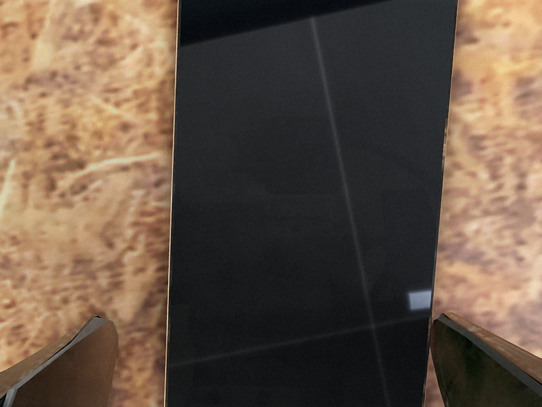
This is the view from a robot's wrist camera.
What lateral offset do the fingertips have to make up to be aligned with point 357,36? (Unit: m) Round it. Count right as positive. 0.02
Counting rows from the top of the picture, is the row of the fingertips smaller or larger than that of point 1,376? smaller
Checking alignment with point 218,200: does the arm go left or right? left
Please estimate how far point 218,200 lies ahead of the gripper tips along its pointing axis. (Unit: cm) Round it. 2
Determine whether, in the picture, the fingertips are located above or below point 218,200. below
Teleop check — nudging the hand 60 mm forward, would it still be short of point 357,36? no
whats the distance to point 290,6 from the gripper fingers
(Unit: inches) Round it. 3
